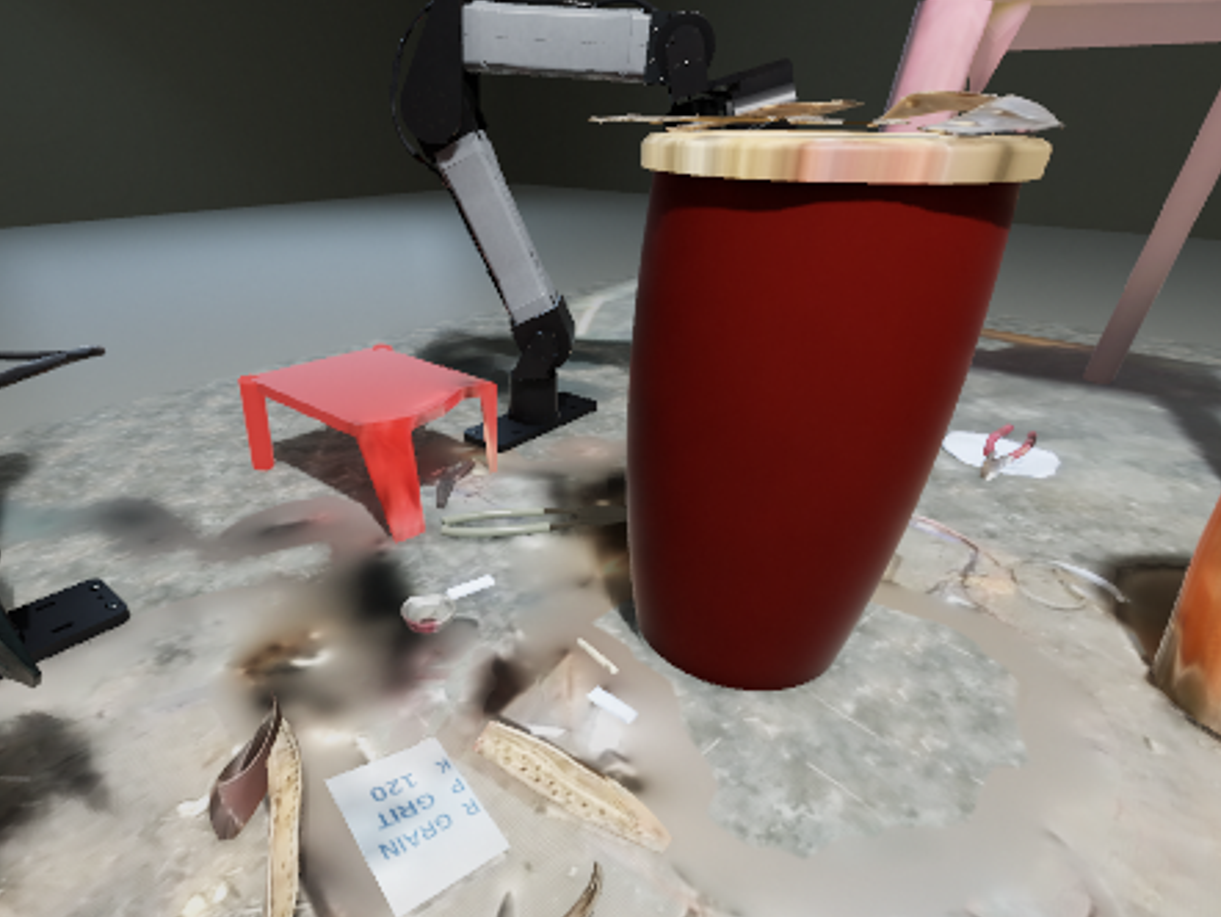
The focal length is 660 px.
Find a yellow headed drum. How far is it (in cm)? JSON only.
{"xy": [750, 487], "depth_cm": 37.4}
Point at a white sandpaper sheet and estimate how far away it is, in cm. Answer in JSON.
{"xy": [407, 857], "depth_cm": 36.8}
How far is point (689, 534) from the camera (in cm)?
41.4
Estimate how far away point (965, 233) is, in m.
0.306
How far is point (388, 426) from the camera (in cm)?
61.7
